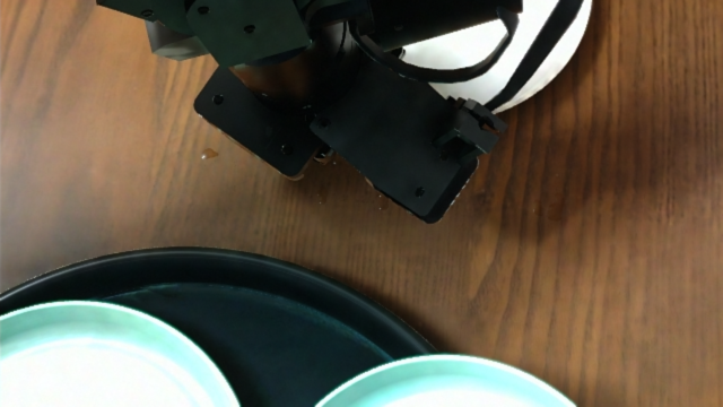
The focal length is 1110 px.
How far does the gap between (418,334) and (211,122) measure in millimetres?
150

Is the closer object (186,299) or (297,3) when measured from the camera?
(297,3)

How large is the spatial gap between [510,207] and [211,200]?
16.6cm

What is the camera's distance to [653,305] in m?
0.600

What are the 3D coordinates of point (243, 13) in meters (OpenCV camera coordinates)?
(-0.040, -0.064, 0.371)

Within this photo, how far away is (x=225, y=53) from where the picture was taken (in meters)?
0.396

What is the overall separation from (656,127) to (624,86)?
0.101 ft

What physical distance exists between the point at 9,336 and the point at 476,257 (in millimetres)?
250

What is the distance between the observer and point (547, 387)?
0.528m

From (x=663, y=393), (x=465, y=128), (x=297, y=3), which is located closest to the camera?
(x=297, y=3)

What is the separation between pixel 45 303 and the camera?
22.75 inches

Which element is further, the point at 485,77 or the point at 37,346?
the point at 485,77

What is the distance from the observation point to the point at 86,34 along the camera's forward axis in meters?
0.647

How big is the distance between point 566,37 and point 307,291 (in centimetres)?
21.5

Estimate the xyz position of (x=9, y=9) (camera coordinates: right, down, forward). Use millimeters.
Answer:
(-207, -114, 651)

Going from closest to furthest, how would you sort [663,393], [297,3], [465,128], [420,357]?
1. [297,3]
2. [465,128]
3. [420,357]
4. [663,393]

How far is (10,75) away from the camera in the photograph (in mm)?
637

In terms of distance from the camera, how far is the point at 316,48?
436 millimetres

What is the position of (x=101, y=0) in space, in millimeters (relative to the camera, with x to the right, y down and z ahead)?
(-84, -66, 359)

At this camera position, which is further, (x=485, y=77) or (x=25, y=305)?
(x=485, y=77)

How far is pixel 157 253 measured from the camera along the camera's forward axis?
0.576 m

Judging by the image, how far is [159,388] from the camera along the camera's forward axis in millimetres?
570

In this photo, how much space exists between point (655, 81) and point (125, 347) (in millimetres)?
336
